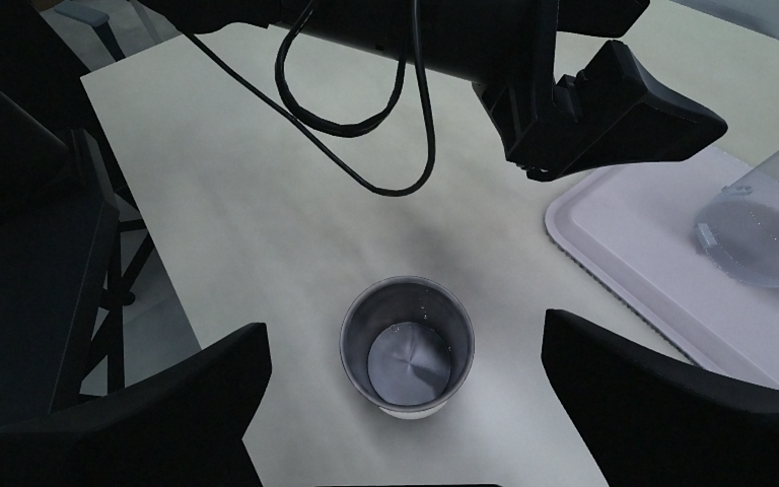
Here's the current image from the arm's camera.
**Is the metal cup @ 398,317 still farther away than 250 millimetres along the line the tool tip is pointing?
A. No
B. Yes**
A

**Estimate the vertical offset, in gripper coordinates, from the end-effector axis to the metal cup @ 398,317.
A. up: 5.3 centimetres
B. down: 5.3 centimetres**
B

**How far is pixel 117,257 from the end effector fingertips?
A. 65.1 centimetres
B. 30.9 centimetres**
B

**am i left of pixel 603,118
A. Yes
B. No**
A

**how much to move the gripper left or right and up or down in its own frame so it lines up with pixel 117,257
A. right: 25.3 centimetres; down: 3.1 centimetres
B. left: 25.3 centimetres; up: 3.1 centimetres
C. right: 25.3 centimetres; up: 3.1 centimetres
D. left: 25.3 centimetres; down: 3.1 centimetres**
D

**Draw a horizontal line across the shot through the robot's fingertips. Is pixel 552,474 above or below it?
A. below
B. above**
A

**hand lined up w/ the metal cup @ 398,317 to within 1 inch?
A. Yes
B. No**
B

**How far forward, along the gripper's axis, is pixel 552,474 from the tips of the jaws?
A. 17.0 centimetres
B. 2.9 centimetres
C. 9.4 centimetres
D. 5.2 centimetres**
D

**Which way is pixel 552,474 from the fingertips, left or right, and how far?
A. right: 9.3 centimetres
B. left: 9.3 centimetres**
A

